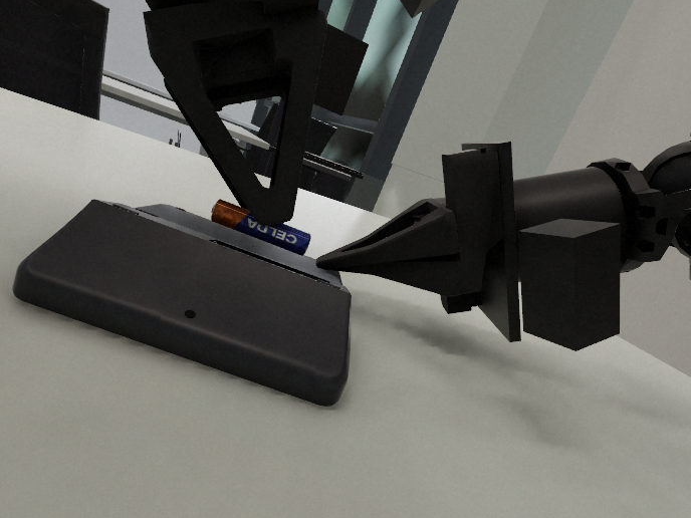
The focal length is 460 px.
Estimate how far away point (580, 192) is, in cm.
22.9
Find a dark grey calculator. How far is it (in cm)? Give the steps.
Pixel: (216, 323)
Edges: (50, 236), (350, 342)
Size in the image = √((350 - 50)² + (342 - 236)²) = 318 px
Physical size ≈ 11.3 cm
Distance from the camera = focal length × physical size / size in the image = 460 × 11.3 / 318 = 16.3 cm
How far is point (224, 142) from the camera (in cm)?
18.3
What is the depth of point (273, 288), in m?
0.174
